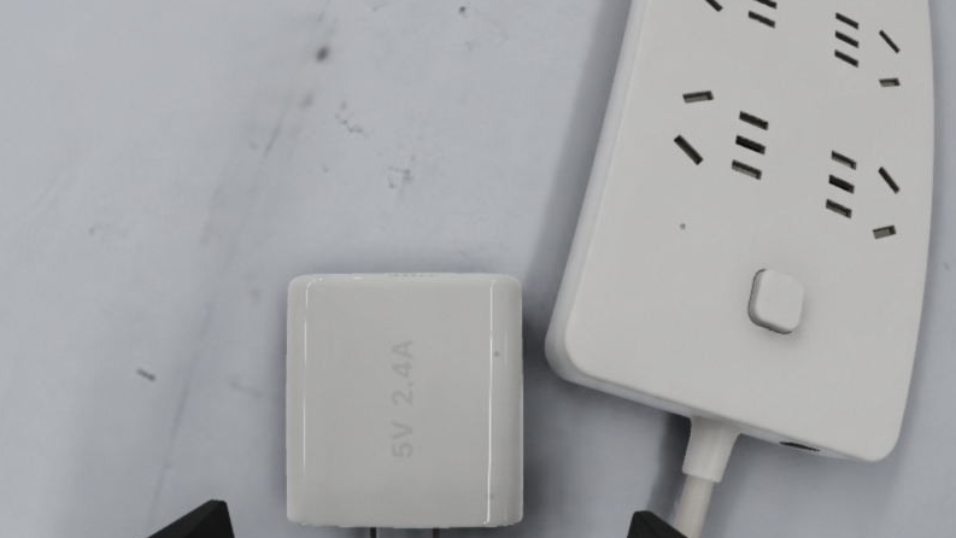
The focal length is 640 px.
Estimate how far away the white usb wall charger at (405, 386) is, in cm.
12.3
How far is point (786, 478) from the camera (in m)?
0.14
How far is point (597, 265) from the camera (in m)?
0.12
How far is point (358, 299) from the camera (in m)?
0.12
